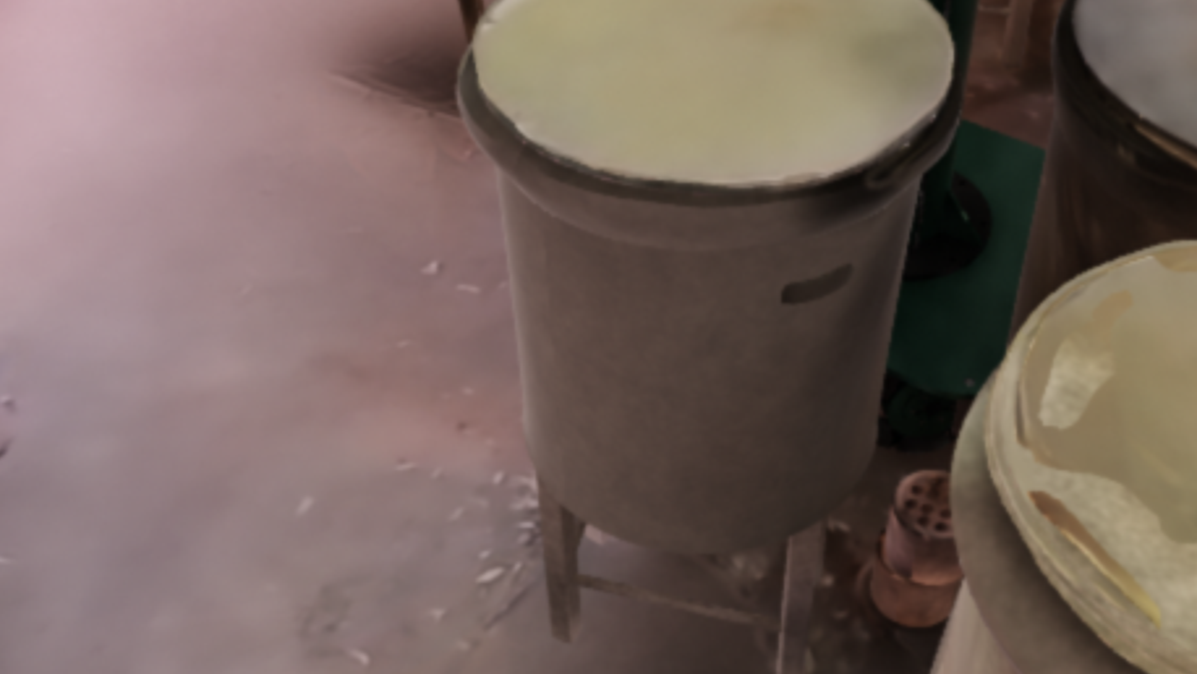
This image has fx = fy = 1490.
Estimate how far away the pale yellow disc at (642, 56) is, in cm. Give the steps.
Physical size ~ 39.9 cm
Opposite edges: (473, 56), (953, 56)
Size in pixels = 953 - 473 = 480 px
Distance = focal length * physical size / size in pixels = 1490 * 39.9 / 480 = 123.9 cm
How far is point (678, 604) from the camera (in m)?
1.687
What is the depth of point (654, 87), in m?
1.187
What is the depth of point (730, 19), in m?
1.261
